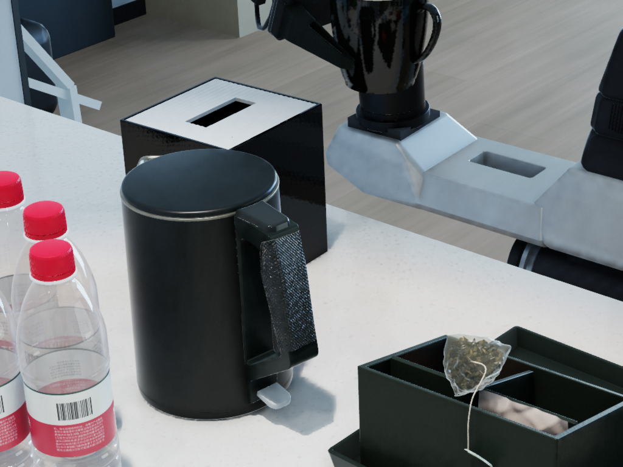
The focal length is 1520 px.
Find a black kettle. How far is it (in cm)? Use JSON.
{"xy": [244, 339], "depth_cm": 116.6}
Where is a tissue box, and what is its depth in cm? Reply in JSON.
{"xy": [174, 115], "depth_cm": 136.8}
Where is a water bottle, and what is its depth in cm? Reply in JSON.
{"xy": [81, 390], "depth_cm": 104.8}
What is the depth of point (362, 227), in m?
1.490
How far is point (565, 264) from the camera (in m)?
1.707
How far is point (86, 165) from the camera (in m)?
1.654
